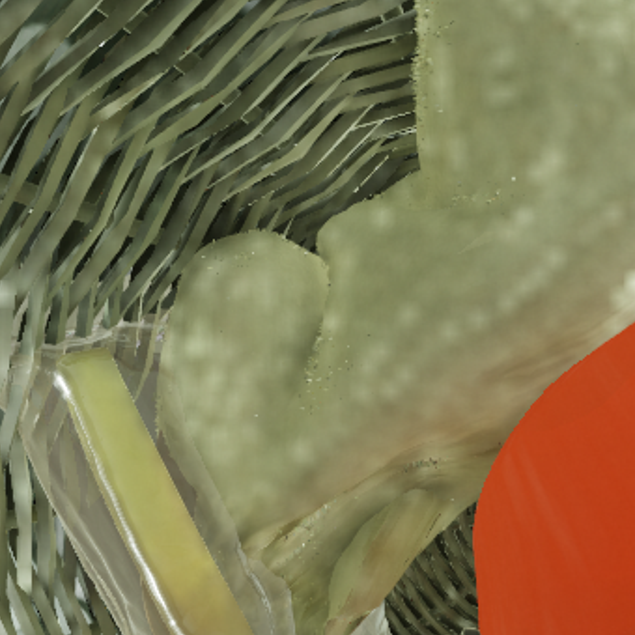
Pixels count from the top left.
Prompt: The spot at x=376, y=381 or the spot at x=617, y=56, which one's closer?
A. the spot at x=617, y=56 B. the spot at x=376, y=381
Response: A.

Prompt: Which one's further back, the spot at x=372, y=329 or the spot at x=346, y=150?
A. the spot at x=372, y=329 B. the spot at x=346, y=150
Response: B.

Prompt: Find out if the spot at x=462, y=309 is farther than 4cm from the camera
A. No B. Yes
Response: B.

Prompt: Give me the depth of the spot at x=333, y=596.
A. 9.9cm B. 24.8cm C. 15.6cm
Response: A.

Prompt: Please tell me the depth of the spot at x=243, y=352 as seen from the camera.
A. 2.1cm B. 3.4cm C. 9.3cm D. 5.6cm
Response: C.

Prompt: How far is the spot at x=243, y=352 to the spot at x=462, y=309?
A. 40.4cm B. 8.6cm C. 18.7cm D. 4.0cm
Response: D.

